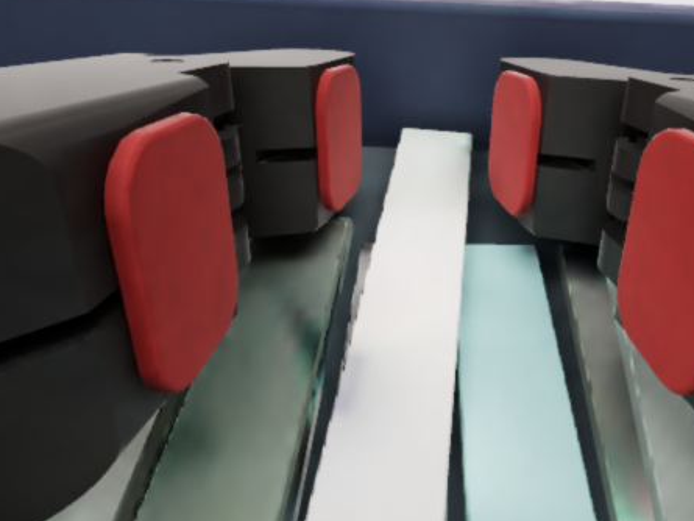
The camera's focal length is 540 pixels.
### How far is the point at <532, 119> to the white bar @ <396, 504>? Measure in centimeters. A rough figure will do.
About 8 cm.

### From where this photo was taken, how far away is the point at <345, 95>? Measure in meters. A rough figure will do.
About 0.13 m.

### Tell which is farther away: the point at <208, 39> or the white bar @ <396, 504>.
The farther one is the point at <208, 39>.

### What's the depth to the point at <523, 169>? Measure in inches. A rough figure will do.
That's 5 in.

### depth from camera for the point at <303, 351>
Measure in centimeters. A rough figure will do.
12 cm.

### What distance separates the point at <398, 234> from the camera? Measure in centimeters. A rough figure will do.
Estimated at 15 cm.

